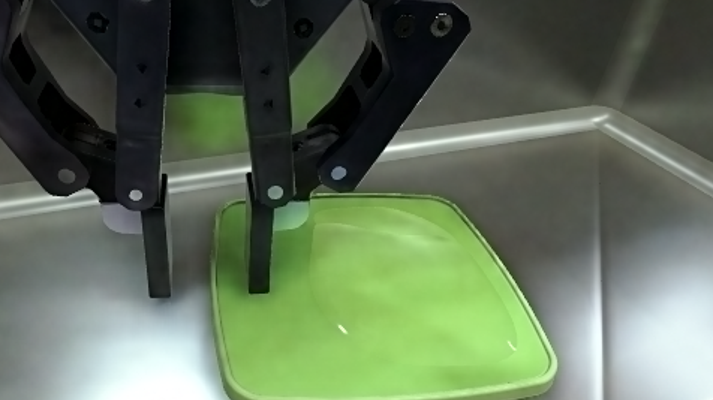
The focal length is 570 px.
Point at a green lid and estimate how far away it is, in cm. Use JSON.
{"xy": [315, 340], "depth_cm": 18.0}
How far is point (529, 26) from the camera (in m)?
0.271
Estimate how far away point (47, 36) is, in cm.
20.1
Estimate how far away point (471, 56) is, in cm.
26.9
